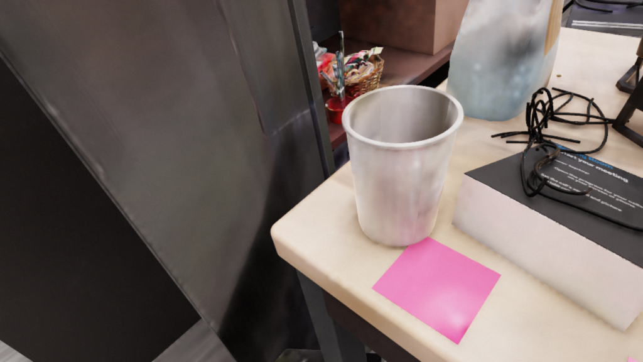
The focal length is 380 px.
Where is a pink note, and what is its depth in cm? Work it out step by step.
Location: (448, 308)
Edge pixels: (397, 258), (479, 309)
Span in the image = √((479 − 397)² + (309 − 258)²) = 97 px
Physical span ≈ 7.6 cm
Depth = focal length × physical span / span in the image = 380 × 7.6 / 97 = 29.8 cm
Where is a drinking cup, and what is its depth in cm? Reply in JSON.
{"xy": [405, 172], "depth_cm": 28.3}
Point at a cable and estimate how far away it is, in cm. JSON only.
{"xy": [588, 119], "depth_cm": 43.4}
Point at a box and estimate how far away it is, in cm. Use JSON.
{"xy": [603, 274], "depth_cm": 26.2}
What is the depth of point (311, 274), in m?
0.368
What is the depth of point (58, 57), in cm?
38.0
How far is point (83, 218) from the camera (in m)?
0.996
